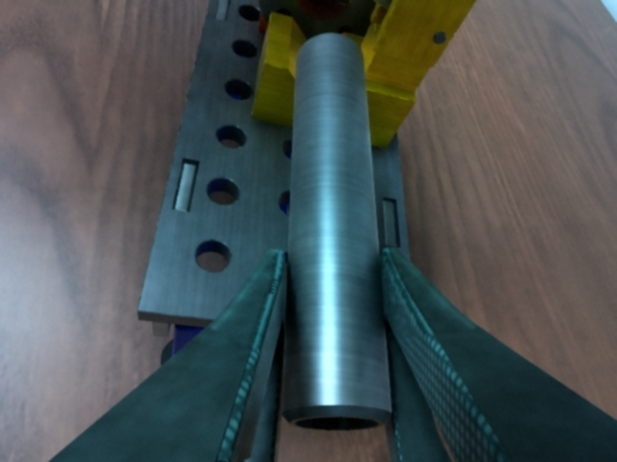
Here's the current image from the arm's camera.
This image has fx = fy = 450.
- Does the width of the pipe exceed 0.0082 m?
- yes
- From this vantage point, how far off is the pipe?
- Depth: 0.083 m.
